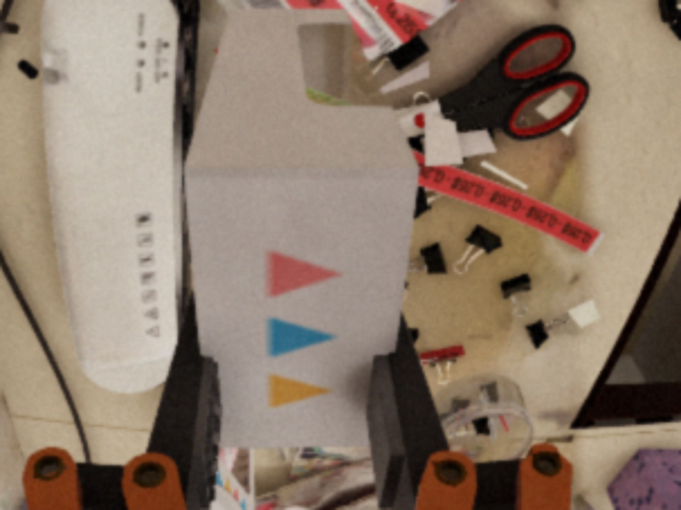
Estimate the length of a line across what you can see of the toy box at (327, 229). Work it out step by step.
Real size: about 4.3 cm
Edges: (189, 229), (410, 229)
Apparent size = 410 - 189 = 221 px
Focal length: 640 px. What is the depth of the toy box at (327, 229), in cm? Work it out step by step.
Depth = focal length * real size / apparent size = 640 * 4.3 / 221 = 12.5 cm
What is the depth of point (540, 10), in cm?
38.5
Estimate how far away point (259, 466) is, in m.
0.635
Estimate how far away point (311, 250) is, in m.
0.125
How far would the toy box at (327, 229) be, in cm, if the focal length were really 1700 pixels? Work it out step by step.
Depth = focal length * real size / apparent size = 1700 * 4.3 / 221 = 33.1 cm
